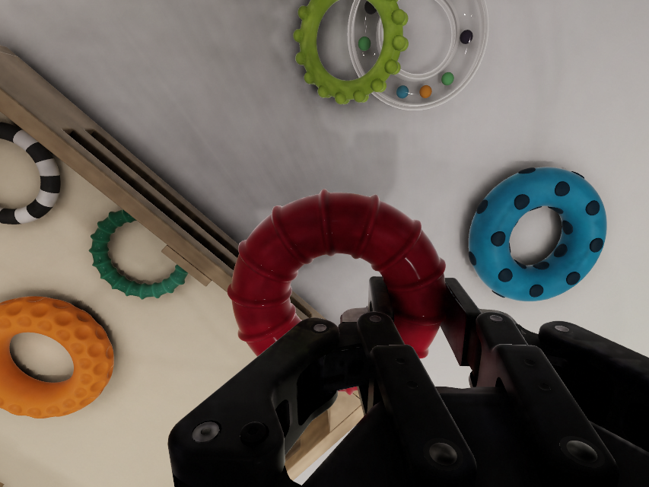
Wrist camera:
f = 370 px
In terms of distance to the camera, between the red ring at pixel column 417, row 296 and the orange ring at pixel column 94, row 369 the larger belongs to the orange ring.
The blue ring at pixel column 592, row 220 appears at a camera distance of 23.8 cm.
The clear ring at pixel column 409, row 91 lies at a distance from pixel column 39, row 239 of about 25.1 cm.
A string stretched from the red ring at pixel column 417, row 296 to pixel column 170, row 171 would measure 17.9 cm.
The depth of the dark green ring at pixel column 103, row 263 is 24.3 cm.
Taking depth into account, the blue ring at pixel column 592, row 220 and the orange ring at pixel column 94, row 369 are 34.6 cm apart.
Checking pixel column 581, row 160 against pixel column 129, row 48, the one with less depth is pixel column 129, row 48.
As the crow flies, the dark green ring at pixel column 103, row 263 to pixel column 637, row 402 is 27.0 cm.
